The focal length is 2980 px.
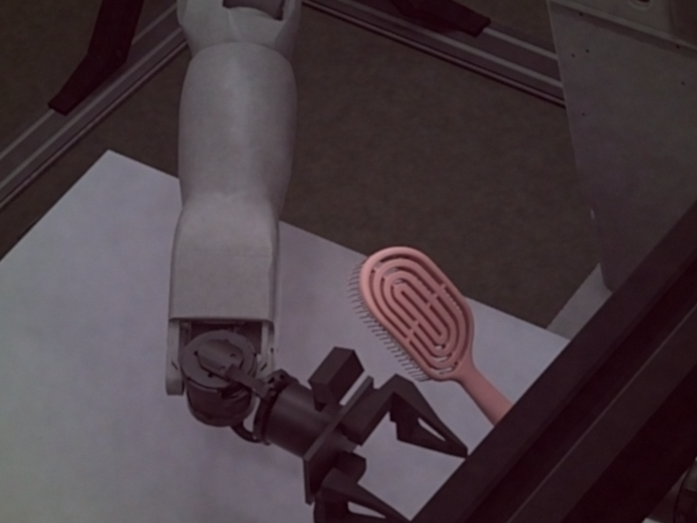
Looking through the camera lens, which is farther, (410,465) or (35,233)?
(35,233)

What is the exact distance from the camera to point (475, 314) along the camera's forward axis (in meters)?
2.78

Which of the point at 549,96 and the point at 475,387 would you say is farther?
the point at 549,96

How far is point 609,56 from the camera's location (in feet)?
8.84

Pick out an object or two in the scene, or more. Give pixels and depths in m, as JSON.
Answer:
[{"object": "pink hairbrush", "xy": [426, 313], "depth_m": 2.347}]

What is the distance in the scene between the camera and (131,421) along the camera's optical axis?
2.77 meters

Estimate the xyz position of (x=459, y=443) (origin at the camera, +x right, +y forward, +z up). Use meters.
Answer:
(0.094, 2.508, -0.153)

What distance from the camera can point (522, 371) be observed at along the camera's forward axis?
8.926 feet

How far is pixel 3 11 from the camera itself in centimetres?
419.4

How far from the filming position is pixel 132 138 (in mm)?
3965

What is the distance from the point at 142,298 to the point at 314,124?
3.548 feet

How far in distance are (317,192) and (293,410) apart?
1.34 meters

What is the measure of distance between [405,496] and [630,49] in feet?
1.47

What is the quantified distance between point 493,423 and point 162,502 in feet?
1.39

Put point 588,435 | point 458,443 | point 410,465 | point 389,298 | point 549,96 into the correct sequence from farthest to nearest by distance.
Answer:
point 549,96, point 410,465, point 458,443, point 389,298, point 588,435

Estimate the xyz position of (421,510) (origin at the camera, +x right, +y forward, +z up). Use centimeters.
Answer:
(2.2, 87.6, -7.3)

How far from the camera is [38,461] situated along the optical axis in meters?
2.75

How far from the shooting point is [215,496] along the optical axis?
8.811 ft
